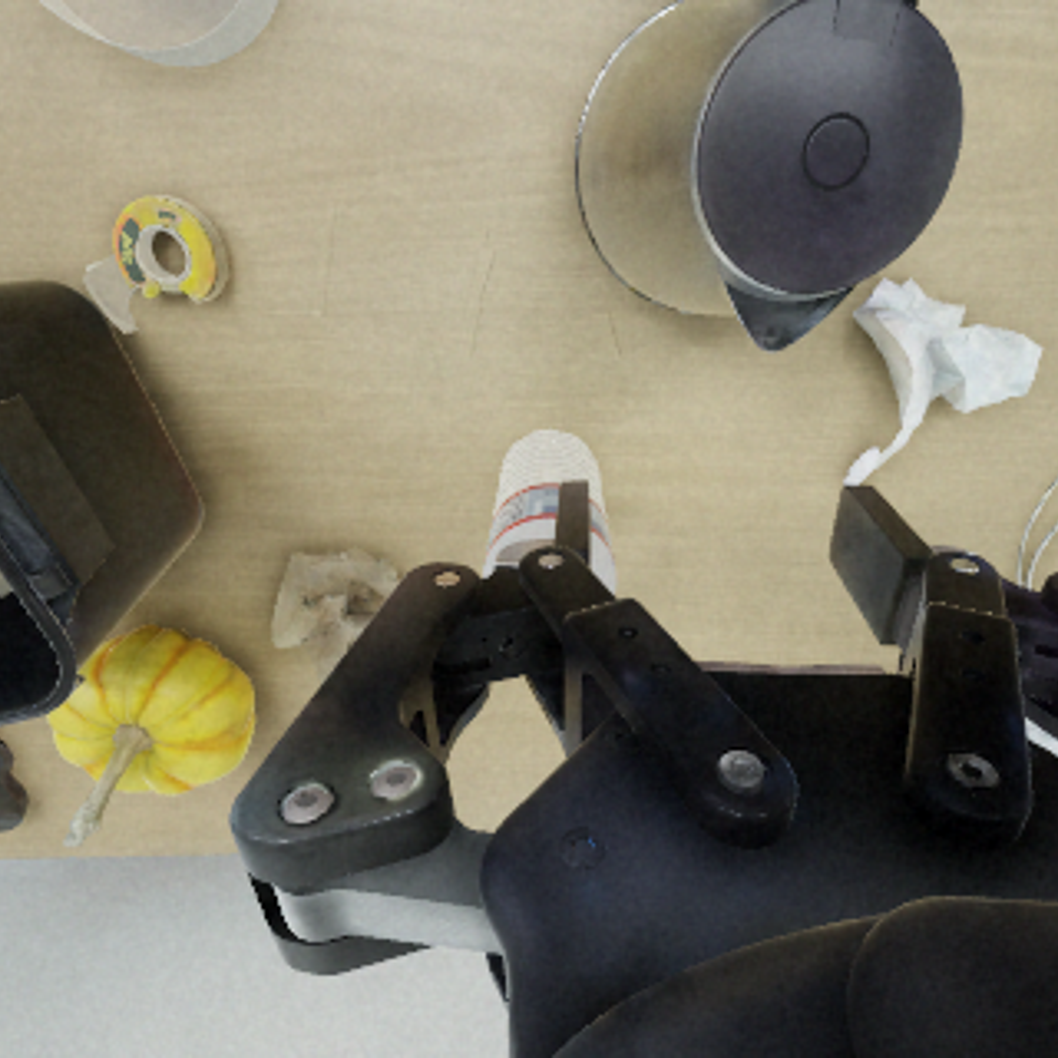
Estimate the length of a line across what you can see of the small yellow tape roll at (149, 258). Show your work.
Physical size ≈ 7.8 cm
Opposite edges: (86, 285), (217, 231)
Size in the image = √((217 - 86)² + (285 - 231)²) = 142 px
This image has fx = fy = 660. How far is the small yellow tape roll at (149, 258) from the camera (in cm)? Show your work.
Distance = focal length · physical size / size in the image = 660 · 7.8 / 142 = 36.3 cm
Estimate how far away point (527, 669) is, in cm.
12.4
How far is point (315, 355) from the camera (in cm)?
39.8
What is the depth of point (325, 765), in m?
0.079
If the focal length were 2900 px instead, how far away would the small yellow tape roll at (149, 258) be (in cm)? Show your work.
Distance = focal length · physical size / size in the image = 2900 · 7.8 / 142 = 159.3 cm
